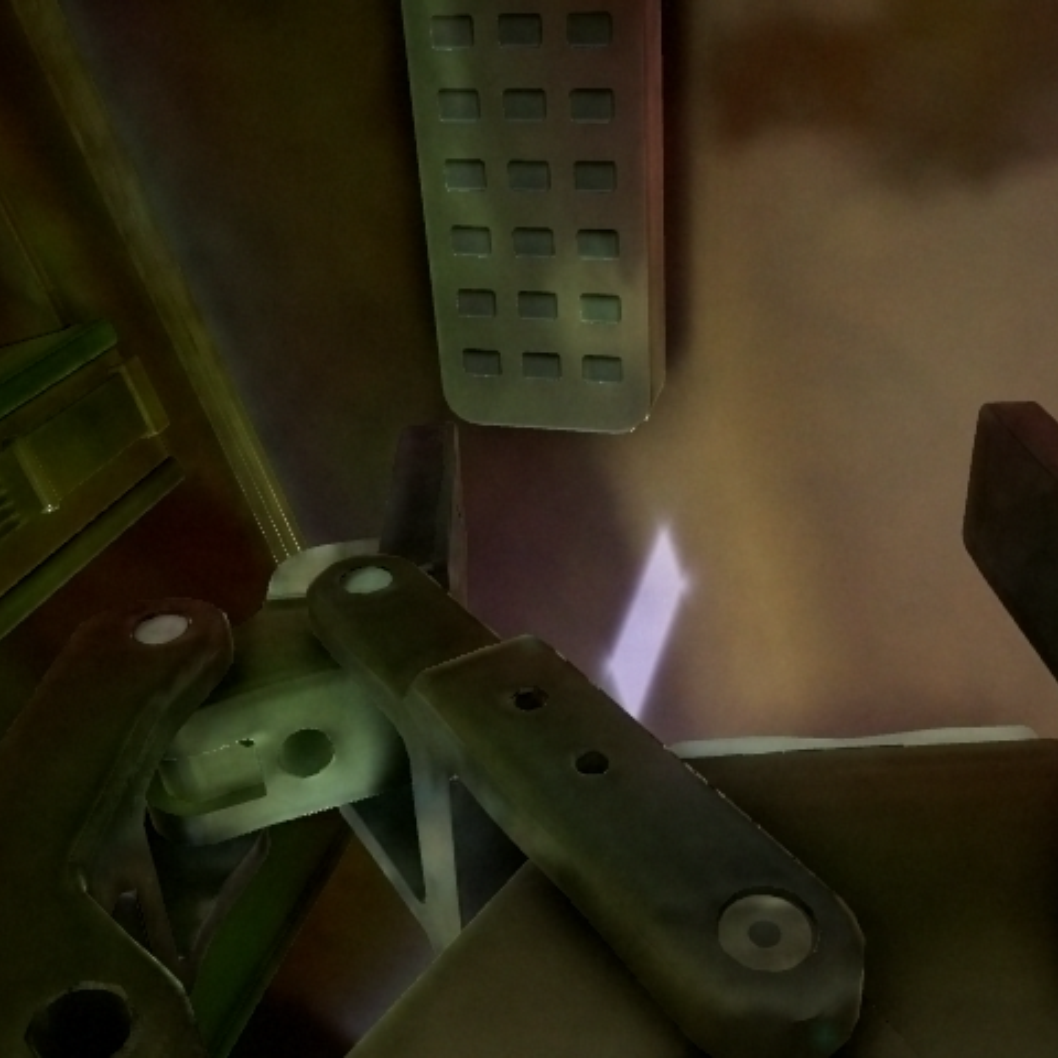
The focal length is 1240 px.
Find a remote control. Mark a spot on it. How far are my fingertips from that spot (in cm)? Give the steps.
Where the fingertips would meet: pixel (710, 461), depth ≈ 17.0 cm
Remote control: pixel (574, 331), depth ≈ 25.0 cm
Ahead = object depth - fingertip depth = 25.0 - 17.0 = 8.0 cm
Right of the fingertips ≈ -1.8 cm
Down from the fingertips ≈ -3.1 cm
Straight-line distance = √(ahead² + right² + down²) = √(8.0² + (-1.8)² + (-3.1)²) = 8.8 cm
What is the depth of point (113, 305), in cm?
29.5
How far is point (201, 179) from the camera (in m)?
0.279
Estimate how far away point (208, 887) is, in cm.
11.4
